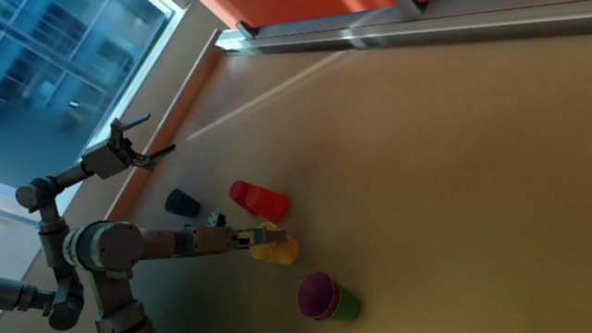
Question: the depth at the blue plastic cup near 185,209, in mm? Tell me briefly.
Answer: 1173 millimeters, roughly.

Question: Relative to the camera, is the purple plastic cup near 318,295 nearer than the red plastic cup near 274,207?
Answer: yes

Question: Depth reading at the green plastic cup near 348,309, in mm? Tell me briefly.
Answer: Maybe 669 millimeters.

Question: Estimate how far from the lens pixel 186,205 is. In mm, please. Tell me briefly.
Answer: Estimated at 1171 millimeters.

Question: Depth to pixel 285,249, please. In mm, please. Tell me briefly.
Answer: Looks like 786 millimeters.

